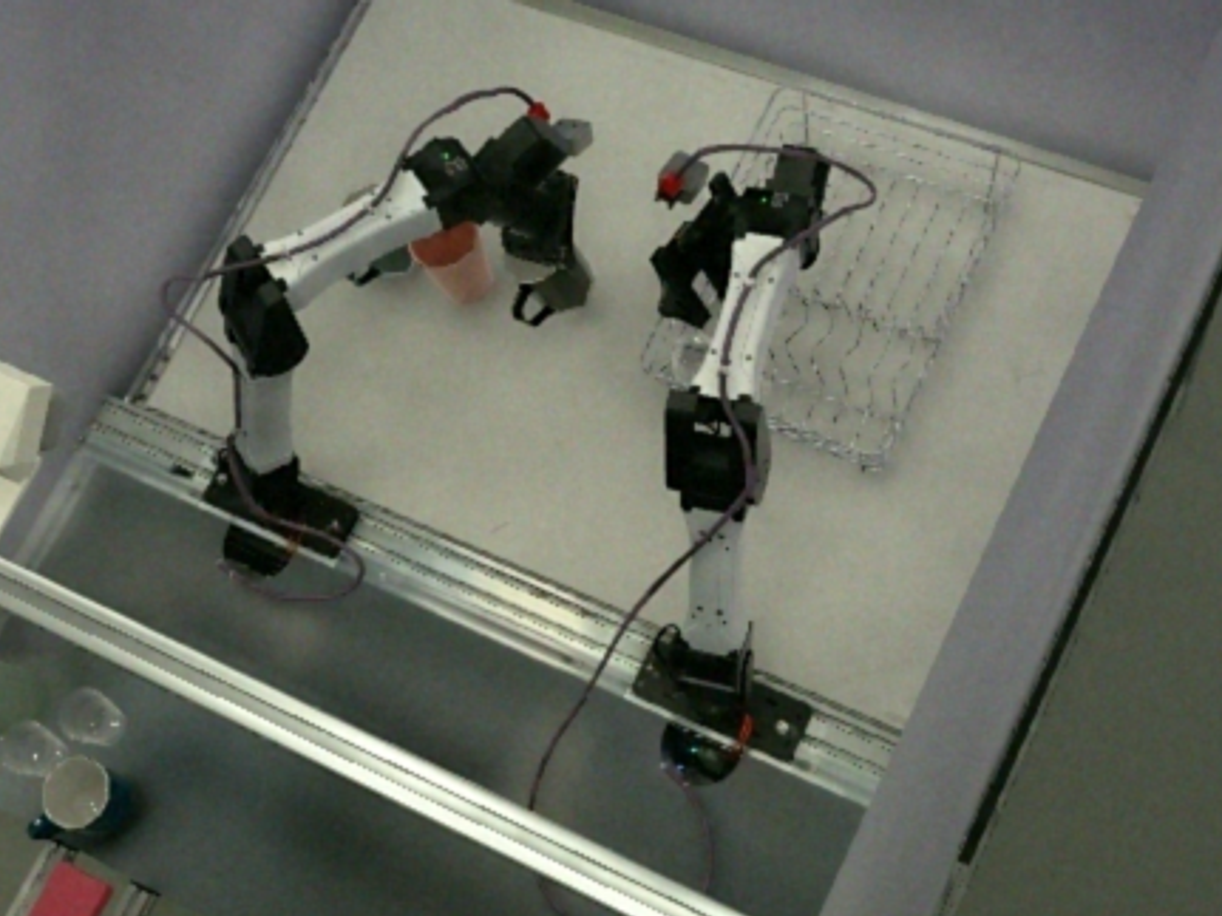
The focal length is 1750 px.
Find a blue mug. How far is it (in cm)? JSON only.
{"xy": [89, 795], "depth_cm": 209.9}
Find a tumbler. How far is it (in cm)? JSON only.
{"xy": [89, 718], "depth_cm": 212.4}
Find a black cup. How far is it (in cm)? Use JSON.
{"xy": [540, 287], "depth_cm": 203.6}
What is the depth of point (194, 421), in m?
2.247
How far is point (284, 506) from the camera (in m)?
2.122
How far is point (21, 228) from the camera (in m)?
2.015
